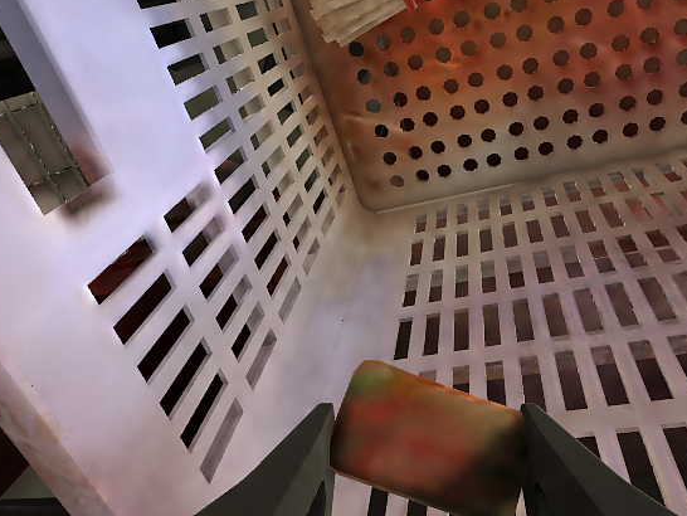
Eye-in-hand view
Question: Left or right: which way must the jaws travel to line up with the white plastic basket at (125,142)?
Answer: Going by the photo, left.

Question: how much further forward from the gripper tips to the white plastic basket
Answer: 9.5 cm or so.

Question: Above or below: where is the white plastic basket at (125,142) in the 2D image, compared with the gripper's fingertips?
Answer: The white plastic basket at (125,142) appears above the gripper's fingertips in the 2D image.

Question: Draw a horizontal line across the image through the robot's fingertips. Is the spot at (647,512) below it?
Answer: Yes.

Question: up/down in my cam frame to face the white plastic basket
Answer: Should be up.

